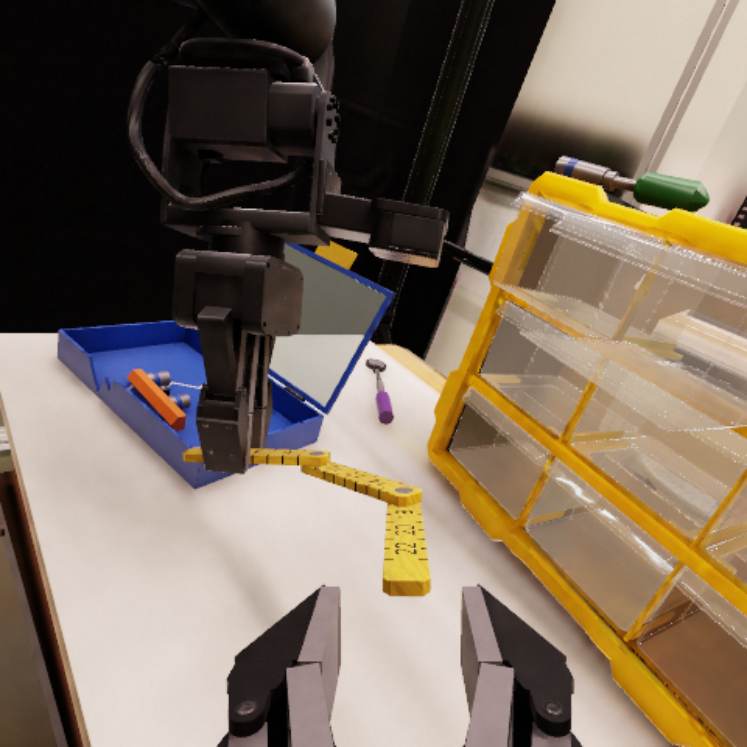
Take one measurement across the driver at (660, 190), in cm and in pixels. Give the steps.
True size ≈ 8.5 cm
Opposite edges: (602, 180), (709, 200)
Apparent size = √((709 - 602)² + (200 - 180)²) = 109 px
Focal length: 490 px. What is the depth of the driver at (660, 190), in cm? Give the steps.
Distance from the camera = focal length · true size / apparent size = 490 · 8.5 / 109 = 38.2 cm
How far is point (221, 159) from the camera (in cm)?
32.0
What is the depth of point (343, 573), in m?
0.377
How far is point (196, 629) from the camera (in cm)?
30.3
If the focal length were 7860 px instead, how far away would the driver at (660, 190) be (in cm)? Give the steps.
Distance from the camera = focal length · true size / apparent size = 7860 · 8.5 / 109 = 612.9 cm
